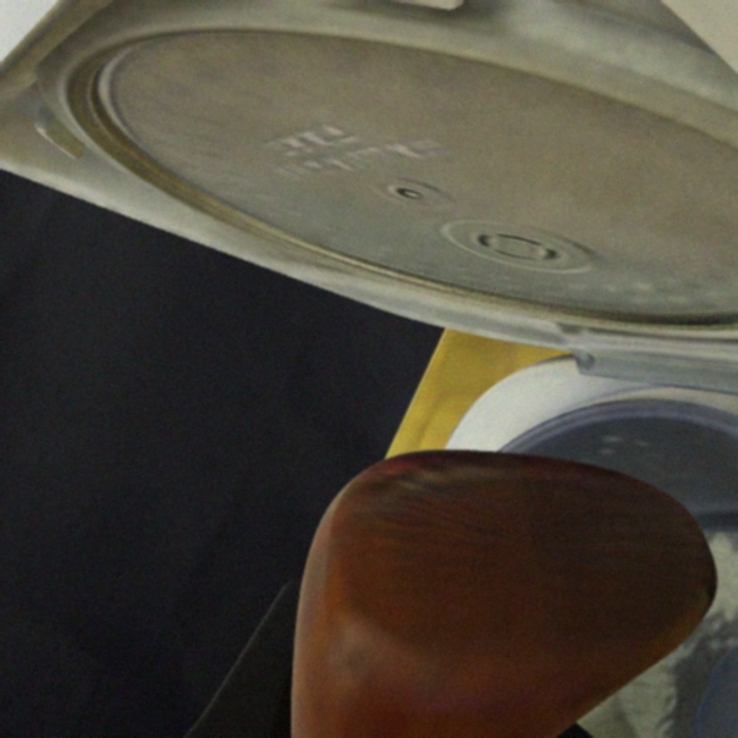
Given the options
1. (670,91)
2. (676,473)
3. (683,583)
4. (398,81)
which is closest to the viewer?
(683,583)

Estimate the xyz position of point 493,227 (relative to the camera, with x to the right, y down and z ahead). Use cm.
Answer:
(3.3, -3.7, 20.1)

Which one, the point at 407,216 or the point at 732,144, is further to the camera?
the point at 407,216

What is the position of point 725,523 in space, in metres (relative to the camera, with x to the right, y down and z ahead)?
(0.162, 0.070, 0.347)

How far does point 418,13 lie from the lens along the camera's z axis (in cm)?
9.9

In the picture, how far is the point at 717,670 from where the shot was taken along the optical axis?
0.326 meters

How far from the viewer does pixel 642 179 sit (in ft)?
0.472

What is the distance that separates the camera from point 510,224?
0.194 m

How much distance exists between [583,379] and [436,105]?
20.3 cm

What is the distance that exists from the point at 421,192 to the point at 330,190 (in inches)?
1.22

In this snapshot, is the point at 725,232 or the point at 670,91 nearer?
the point at 670,91

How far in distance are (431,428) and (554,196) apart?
44.4 cm

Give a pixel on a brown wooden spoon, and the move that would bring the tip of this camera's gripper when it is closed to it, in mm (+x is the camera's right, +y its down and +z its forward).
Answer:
[547, 598], offset (10, -20, -62)

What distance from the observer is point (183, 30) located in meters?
0.120

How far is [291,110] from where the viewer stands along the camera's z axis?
15.6 cm

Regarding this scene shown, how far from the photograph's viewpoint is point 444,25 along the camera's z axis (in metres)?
0.099

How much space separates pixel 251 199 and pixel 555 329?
126 mm

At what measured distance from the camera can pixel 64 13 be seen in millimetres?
111
